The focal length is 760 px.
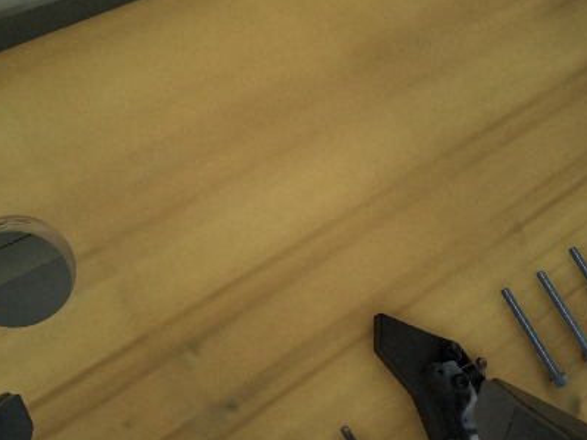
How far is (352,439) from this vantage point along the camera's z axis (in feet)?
1.195

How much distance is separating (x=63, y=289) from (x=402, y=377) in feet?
2.586

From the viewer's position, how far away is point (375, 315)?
0.390 m

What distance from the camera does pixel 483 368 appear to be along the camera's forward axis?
0.396 metres

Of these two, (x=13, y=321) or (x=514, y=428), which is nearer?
(x=514, y=428)

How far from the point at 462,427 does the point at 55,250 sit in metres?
0.651

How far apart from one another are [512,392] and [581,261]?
343mm

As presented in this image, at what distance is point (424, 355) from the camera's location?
385mm

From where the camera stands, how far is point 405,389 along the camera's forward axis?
38.6 centimetres

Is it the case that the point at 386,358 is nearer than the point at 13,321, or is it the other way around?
the point at 386,358

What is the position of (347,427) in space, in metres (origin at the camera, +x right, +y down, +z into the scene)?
(0.026, 0.100, 0.367)

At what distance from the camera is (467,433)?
36.8cm

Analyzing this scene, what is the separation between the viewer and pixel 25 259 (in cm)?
86.5

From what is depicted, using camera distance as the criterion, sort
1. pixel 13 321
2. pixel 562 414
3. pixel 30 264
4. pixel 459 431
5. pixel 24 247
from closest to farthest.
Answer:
1. pixel 562 414
2. pixel 459 431
3. pixel 24 247
4. pixel 30 264
5. pixel 13 321

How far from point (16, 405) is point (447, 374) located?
0.887 feet

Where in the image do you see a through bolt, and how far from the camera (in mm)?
(545, 356), 417 mm

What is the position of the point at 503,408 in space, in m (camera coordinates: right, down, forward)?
(0.036, 0.032, 0.130)

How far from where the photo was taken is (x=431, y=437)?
0.379 m
